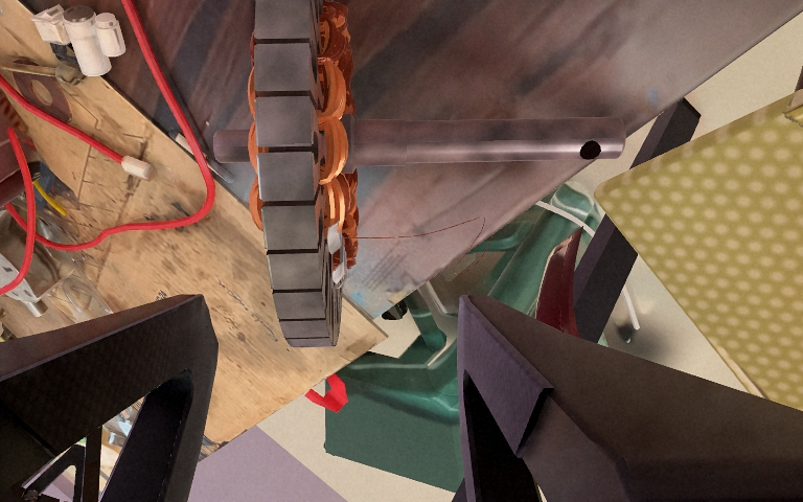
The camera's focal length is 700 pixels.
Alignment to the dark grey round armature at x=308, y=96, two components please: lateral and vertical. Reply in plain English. Lining up the fingers on the dark grey round armature at x=308, y=96 means moving them 0.010m left and 0.027m up.
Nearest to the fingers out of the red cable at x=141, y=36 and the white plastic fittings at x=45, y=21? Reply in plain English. Of the white plastic fittings at x=45, y=21 and the red cable at x=141, y=36, the fingertips are closer to the red cable.
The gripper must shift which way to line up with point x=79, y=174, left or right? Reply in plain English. In this image, point x=79, y=174 sits on the gripper's left.
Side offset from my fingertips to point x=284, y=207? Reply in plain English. I need to move sideways to line up with point x=284, y=207, and the move is 0.016m left.
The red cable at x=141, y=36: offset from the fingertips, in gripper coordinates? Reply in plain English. In the end effector's frame, the offset from the fingertips to the red cable at x=141, y=36 is 0.107m left, 0.015m up and 0.227m forward.
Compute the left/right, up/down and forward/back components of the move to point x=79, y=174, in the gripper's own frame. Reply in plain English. The fingertips will meet point x=79, y=174 after a gripper-frame move of 0.190m left, 0.082m down and 0.315m forward.
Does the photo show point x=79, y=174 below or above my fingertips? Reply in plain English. Point x=79, y=174 appears above the fingertips in the photo.
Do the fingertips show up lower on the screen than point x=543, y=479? No.
